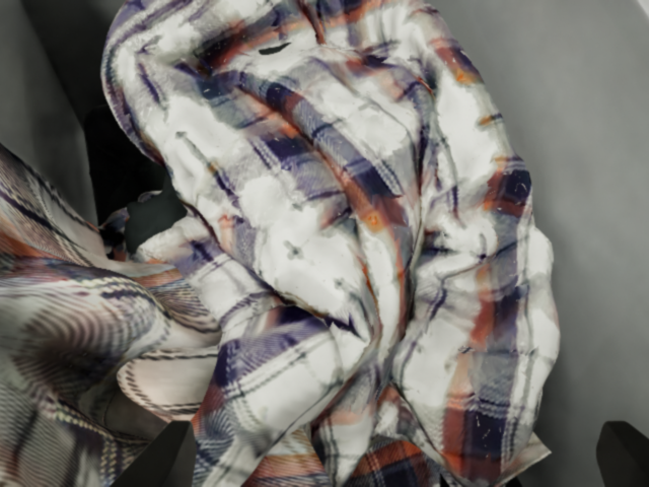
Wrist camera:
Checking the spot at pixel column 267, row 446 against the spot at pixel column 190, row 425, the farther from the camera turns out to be the spot at pixel column 267, row 446.
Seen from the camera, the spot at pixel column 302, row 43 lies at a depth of 20.3 inches.
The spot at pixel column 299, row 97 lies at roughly 15.7 inches from the camera.
